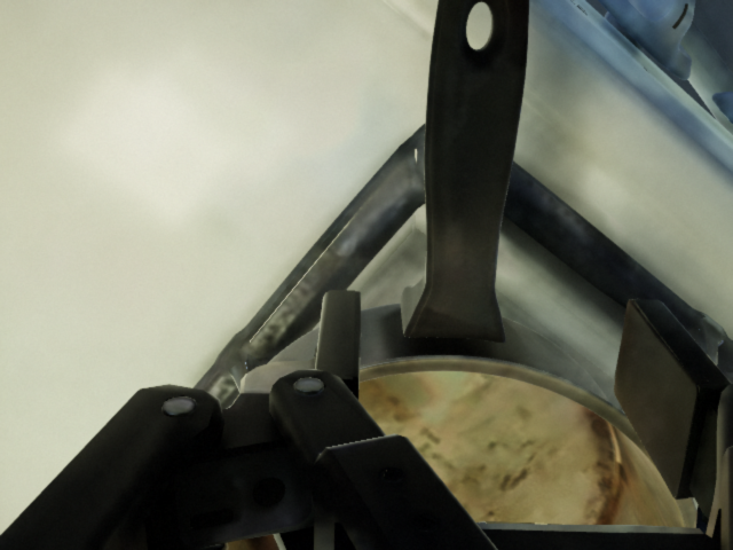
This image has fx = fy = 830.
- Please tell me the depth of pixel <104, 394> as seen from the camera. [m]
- 0.321 m
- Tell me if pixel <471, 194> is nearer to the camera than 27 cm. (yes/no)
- Yes
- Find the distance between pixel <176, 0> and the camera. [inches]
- 10.4 in
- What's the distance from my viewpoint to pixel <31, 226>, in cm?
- 29.4 cm
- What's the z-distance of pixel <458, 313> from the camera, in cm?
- 22.3 cm
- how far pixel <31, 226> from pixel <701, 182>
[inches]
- 9.2 in
